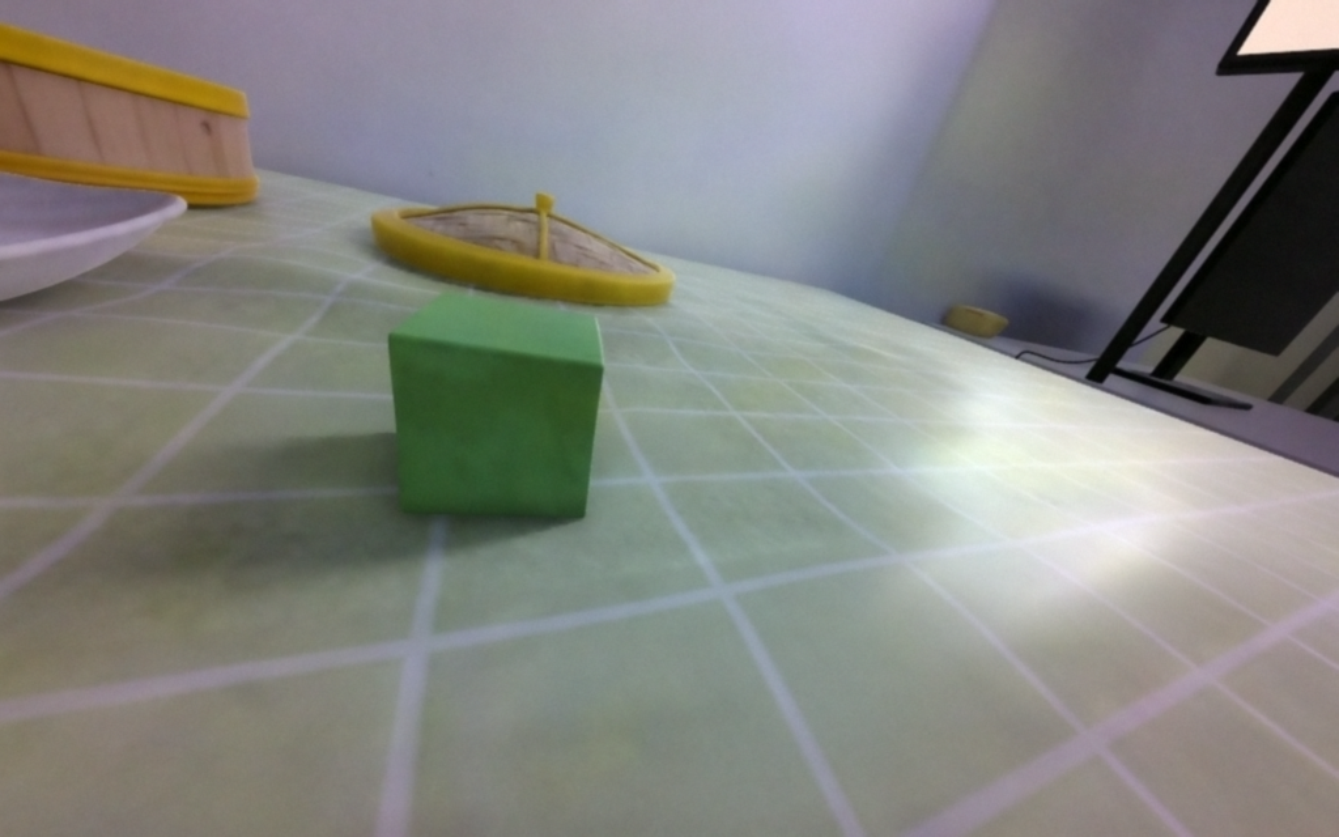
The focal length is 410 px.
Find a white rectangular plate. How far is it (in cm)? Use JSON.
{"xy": [54, 219], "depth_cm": 14.0}
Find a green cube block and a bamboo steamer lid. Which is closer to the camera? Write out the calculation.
Green cube block: pixel (458, 399), depth ≈ 7.1 cm
Bamboo steamer lid: pixel (553, 246), depth ≈ 27.2 cm
Depths: 7.1 < 27.2
Closer to the camera: green cube block
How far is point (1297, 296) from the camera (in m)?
0.789
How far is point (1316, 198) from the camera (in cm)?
64.6
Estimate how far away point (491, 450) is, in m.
0.076
